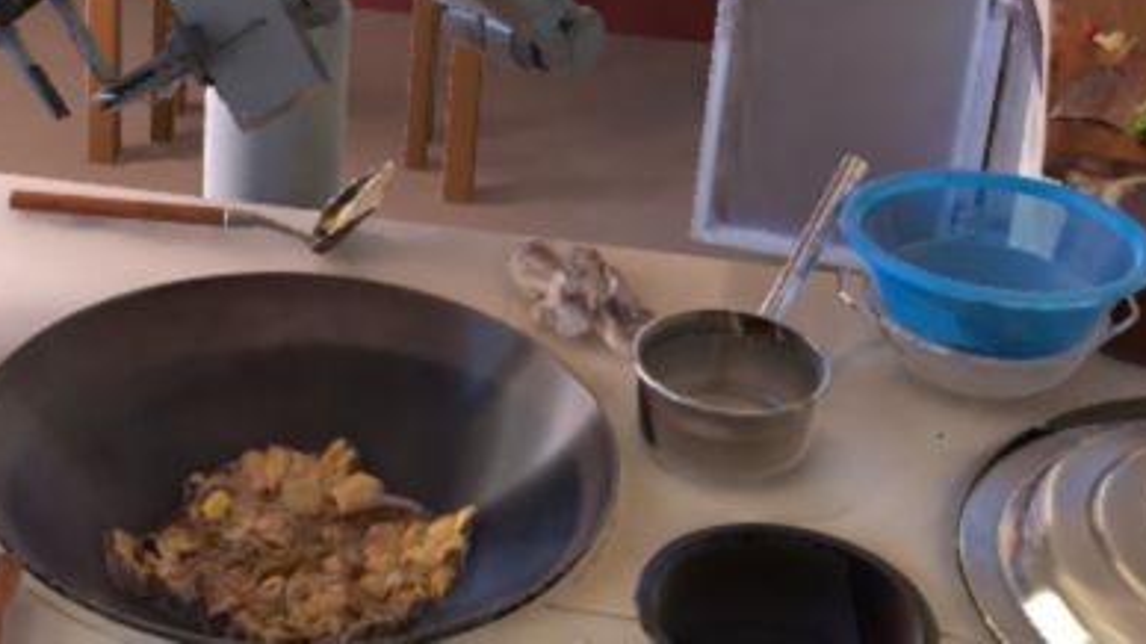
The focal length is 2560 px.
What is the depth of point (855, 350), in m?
2.420
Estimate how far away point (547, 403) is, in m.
2.346
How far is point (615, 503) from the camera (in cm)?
218.6
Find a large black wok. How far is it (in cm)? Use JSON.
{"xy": [423, 379], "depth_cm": 243.6}
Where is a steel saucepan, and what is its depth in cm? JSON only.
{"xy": [757, 367], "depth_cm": 227.8}
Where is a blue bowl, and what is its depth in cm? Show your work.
Pixel: (1052, 276)
Edges: (848, 244), (1144, 286)
Size in the image = sqrt((1144 - 848)**2 + (286 - 244)**2) = 299 px
True size ~ 25.6 cm
Depth = focal length * true size / size in the image = 2560 * 25.6 / 299 = 219.2 cm
